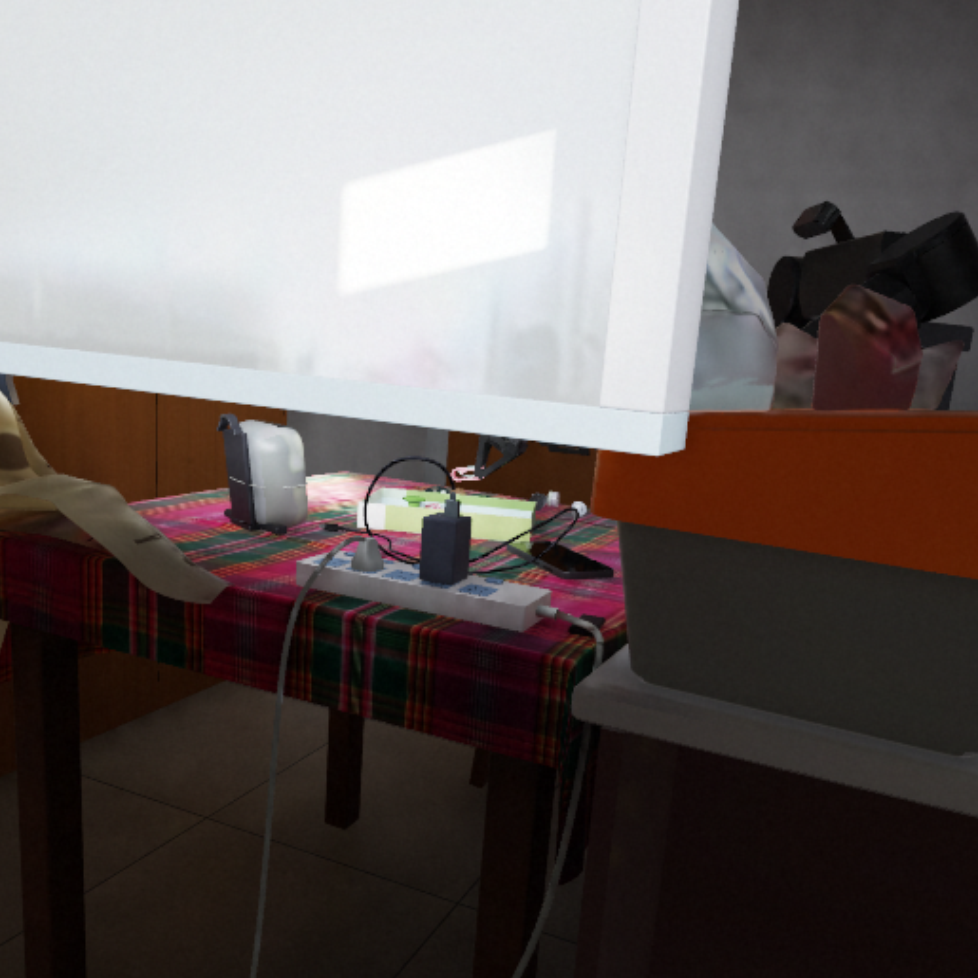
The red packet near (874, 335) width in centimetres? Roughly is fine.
Around 8 centimeters, I'd say.
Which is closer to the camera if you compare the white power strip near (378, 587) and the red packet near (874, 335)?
The red packet is nearer the lens.
